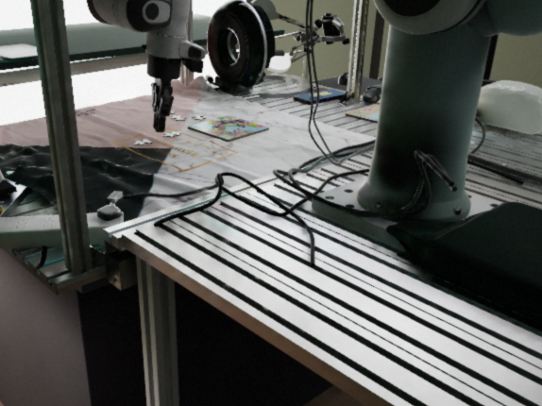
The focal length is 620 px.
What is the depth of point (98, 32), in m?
2.791
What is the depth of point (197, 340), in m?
1.253
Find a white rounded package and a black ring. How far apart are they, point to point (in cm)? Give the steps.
White rounded package: at (521, 113), depth ~ 132.0 cm
Black ring: at (233, 22), depth ~ 179.2 cm
Gap in the image plane ~ 71.8 cm
Depth gap = 179.2 - 132.0 = 47.2 cm
Total distance = sqrt(gap in the image plane**2 + depth gap**2) = sqrt(71.8**2 + 47.2**2) = 85.9 cm
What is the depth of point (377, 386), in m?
0.608
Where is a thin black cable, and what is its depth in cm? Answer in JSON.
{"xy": [292, 213], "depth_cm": 93.9}
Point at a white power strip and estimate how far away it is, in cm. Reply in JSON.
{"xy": [31, 236], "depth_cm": 98.5}
